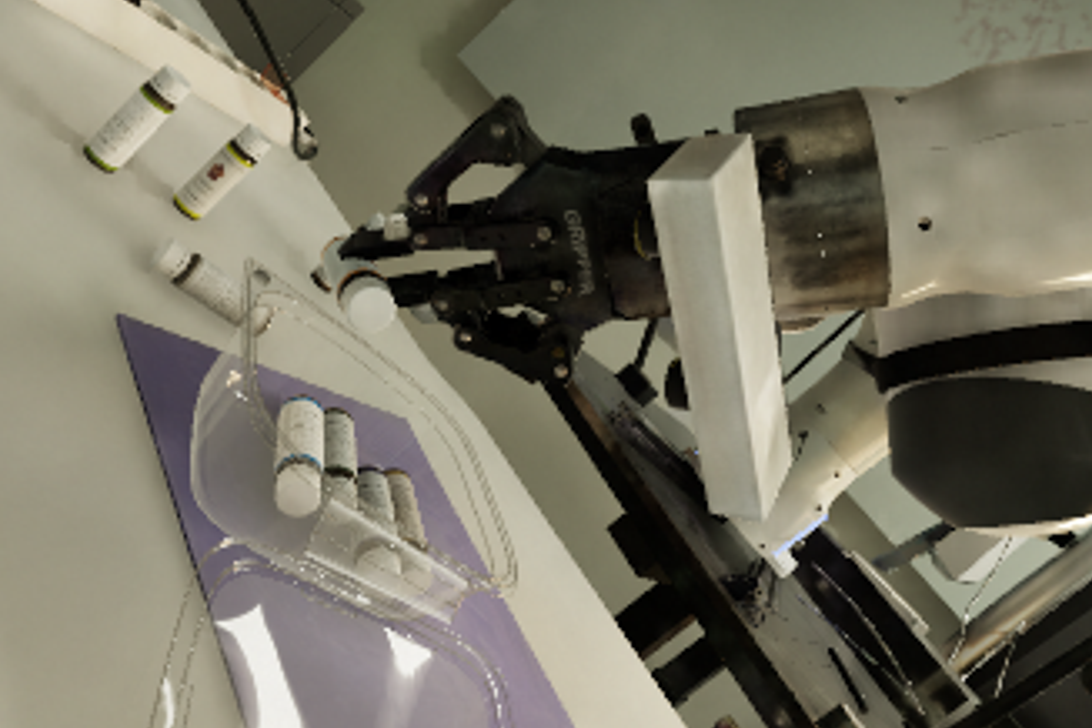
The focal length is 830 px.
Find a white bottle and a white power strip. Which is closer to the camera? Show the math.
White bottle: at (135, 121), depth ≈ 52.0 cm
White power strip: at (115, 18), depth ≈ 69.3 cm
Depths: 52.0 < 69.3
Closer to the camera: white bottle
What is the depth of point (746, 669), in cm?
80.4
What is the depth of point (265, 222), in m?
0.708
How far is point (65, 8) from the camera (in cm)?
66.2
